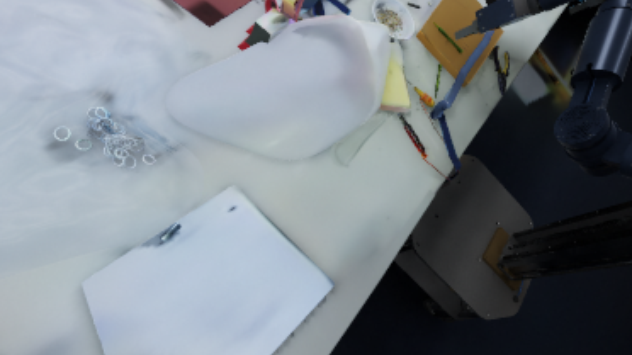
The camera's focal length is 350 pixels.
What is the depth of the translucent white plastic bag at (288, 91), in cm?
57.8
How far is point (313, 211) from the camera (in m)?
0.60
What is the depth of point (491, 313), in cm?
123.5
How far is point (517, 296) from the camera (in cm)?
130.9
